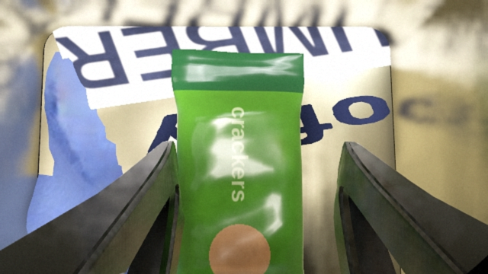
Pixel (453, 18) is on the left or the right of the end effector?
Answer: right
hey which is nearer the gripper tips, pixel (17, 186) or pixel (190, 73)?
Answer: pixel (190, 73)
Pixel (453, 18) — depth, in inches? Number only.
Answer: 4.1
